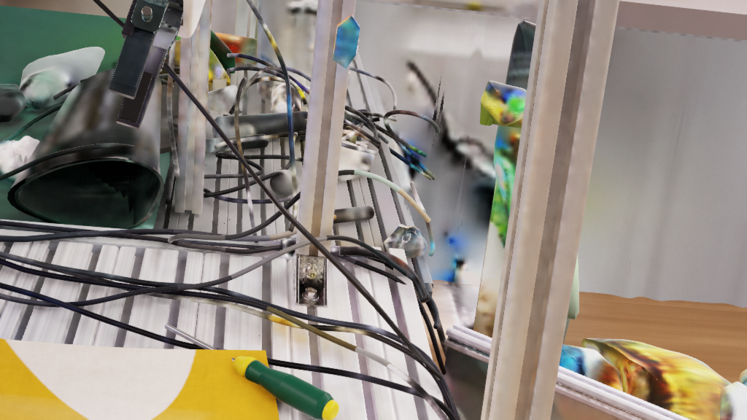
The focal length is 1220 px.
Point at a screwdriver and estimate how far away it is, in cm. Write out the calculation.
Pixel: (305, 393)
Edge pixels: (277, 399), (290, 374)
Apparent size = sqrt((290 - 277)^2 + (399 - 374)^2) = 28 px
Real size: about 2.1 cm
Depth = focal length * real size / apparent size = 1220 * 2.1 / 28 = 91.5 cm
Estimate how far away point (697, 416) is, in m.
1.351
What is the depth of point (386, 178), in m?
1.546
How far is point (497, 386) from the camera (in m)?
0.619
